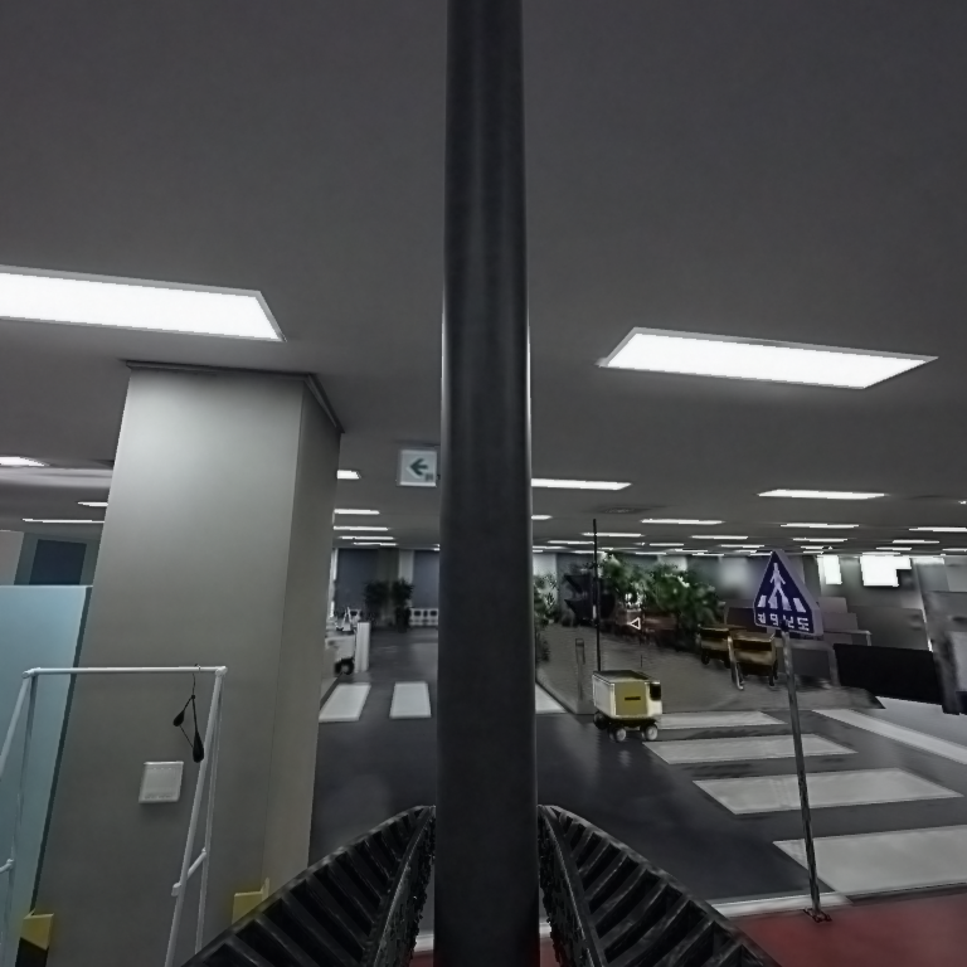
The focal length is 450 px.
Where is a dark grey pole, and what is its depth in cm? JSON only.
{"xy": [479, 683], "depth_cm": 7.4}
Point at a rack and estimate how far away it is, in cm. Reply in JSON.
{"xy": [198, 753], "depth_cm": 124.1}
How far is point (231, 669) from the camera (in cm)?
163.4
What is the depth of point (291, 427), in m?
1.828
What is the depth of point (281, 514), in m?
1.759
